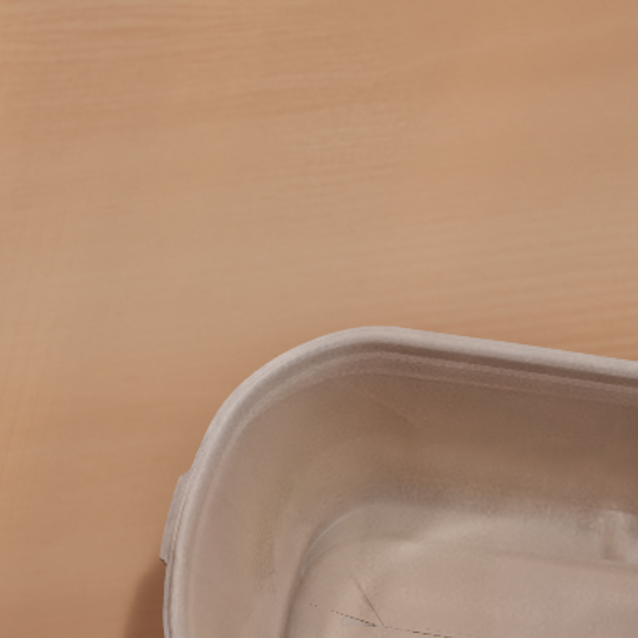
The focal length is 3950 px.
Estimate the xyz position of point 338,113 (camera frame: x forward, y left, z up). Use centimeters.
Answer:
(104.5, -0.5, 5.4)

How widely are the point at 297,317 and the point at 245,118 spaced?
6.2 cm

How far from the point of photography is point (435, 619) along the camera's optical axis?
3.181 feet

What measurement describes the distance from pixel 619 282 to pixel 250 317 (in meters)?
0.10

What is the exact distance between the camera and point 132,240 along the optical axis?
1.03m

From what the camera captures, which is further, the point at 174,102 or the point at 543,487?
the point at 174,102

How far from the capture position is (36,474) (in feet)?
3.29

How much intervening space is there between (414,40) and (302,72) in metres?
0.03

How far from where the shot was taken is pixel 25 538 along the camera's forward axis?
99.6cm

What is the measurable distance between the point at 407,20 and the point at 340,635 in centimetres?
18.1

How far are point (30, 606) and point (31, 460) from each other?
41 mm

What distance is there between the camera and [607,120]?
1035 mm

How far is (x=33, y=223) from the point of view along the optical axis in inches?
40.93

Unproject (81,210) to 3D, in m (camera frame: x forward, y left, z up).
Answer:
(1.040, 0.063, 0.029)

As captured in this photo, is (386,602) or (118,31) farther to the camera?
(118,31)

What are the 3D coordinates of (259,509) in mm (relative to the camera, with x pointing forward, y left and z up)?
(962, 14, -46)

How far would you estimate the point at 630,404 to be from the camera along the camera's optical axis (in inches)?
37.24

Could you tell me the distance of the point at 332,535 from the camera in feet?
3.23

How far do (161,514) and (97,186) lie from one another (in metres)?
0.10

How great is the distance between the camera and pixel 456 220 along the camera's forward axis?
3.367ft
